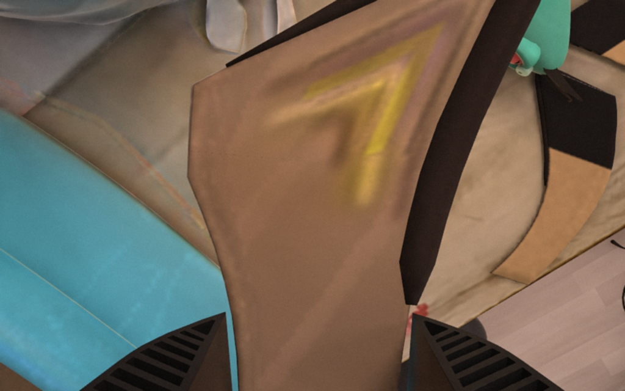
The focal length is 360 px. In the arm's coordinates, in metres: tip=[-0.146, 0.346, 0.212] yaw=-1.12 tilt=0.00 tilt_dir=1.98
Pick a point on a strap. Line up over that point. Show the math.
Strap: at (581, 179)
Going straight down, the gripper lands at: (315, 180)
Error right in the picture: about 0.202 m
Error up in the picture: about 0.001 m
Picture right, in the arm's axes = (cos(yaw), sin(yaw)) = (cos(-1.12), sin(-1.12)) = (0.436, -0.900)
Picture up, in the arm's axes = (-sin(yaw), cos(yaw)) = (0.900, 0.436)
Move = error right * picture right + error up * picture up = 0.202 * (0.436, -0.900) + 0.001 * (0.900, 0.436) = (0.089, -0.181) m
Target = tip + move = (-0.146, 0.346) + (0.089, -0.181) = (-0.057, 0.165) m
Length of the move = sqrt(0.089^2 + (-0.181)^2) = 0.202 m
Already lined up (within 0.02 m)? 0.202 >= 0.02, so no
